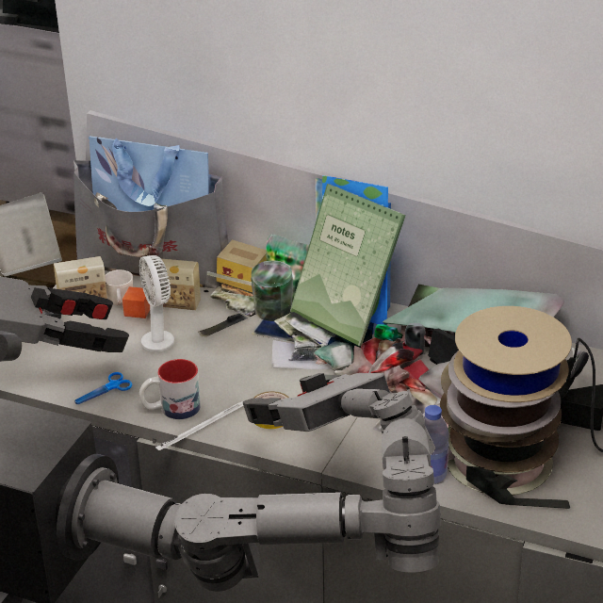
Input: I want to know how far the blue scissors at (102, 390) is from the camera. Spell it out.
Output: Two hundred ninety-six centimetres
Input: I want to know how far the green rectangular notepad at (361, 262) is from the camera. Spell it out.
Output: Three hundred two centimetres
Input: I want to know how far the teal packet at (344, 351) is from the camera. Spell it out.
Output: Three hundred one centimetres
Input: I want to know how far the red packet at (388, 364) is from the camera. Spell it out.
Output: Two hundred ninety centimetres
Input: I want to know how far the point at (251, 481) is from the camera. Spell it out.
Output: Two hundred eighty-three centimetres
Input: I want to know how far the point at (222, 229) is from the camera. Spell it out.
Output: Three hundred twenty-four centimetres
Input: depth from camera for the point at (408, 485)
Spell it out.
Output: Two hundred three centimetres
